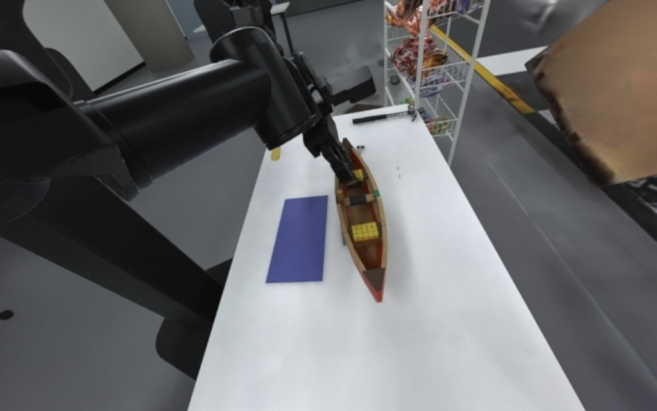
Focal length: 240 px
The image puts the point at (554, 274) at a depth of 113.5 centimetres.
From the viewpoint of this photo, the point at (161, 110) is 19.8 centimetres away.
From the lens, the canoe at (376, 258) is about 45.7 centimetres away.
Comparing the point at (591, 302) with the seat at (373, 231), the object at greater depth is the point at (591, 302).
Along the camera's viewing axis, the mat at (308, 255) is 56.0 centimetres out.
